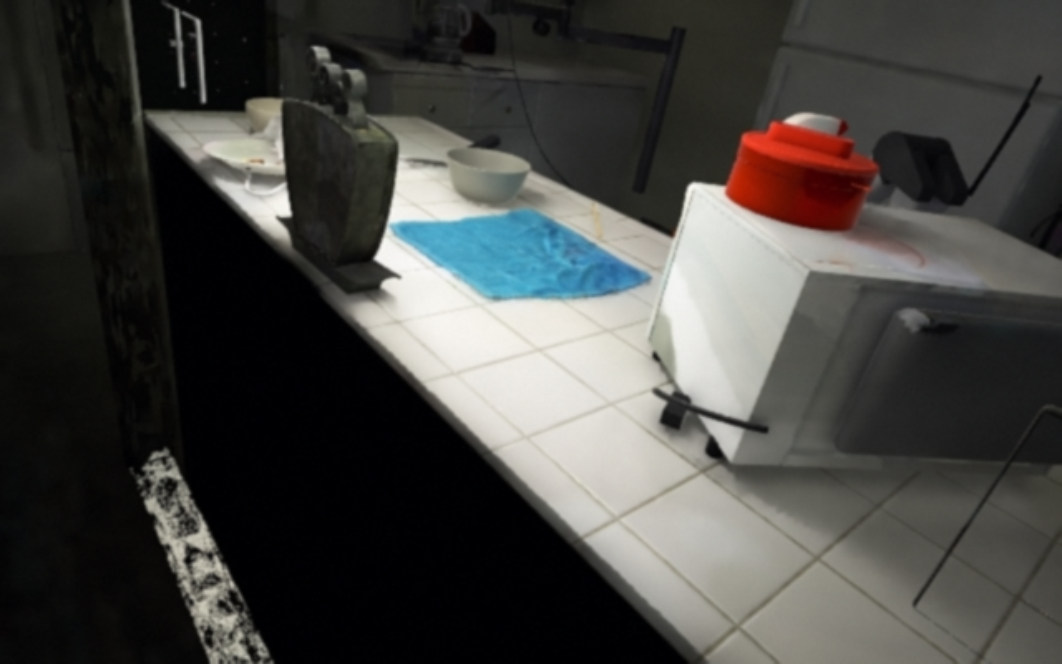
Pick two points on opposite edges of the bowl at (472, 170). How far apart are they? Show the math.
True size ~ 13.0 cm
Opposite edges: (450, 175), (527, 175)
Size in pixels = 527 - 450 = 77 px
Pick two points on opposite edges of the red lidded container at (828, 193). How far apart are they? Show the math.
True size ~ 11.8 cm
Opposite edges: (730, 174), (862, 208)
Size in pixels = sqrt((862 - 730)**2 + (208 - 174)**2) = 136 px
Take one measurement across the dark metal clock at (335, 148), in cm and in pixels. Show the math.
True size ~ 24.0 cm
Opposite edges: (334, 65), (339, 288)
Size in pixels = sqrt((339 - 334)**2 + (288 - 65)**2) = 223 px
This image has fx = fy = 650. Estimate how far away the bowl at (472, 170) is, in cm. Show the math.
Depth = focal length * true size / size in pixels = 650 * 13.0 / 77 = 109.7 cm
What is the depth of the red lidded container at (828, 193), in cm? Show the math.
Depth = focal length * true size / size in pixels = 650 * 11.8 / 136 = 56.4 cm
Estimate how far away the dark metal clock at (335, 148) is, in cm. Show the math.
Depth = focal length * true size / size in pixels = 650 * 24.0 / 223 = 70.0 cm
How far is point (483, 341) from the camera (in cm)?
69.9
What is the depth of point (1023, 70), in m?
1.716
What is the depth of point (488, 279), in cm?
83.1
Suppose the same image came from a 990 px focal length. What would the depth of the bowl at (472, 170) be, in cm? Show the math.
Depth = focal length * true size / size in pixels = 990 * 13.0 / 77 = 167.1 cm
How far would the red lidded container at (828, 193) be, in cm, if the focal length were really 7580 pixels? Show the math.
Depth = focal length * true size / size in pixels = 7580 * 11.8 / 136 = 657.7 cm
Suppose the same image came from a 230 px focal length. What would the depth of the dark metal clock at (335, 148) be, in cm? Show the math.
Depth = focal length * true size / size in pixels = 230 * 24.0 / 223 = 24.8 cm
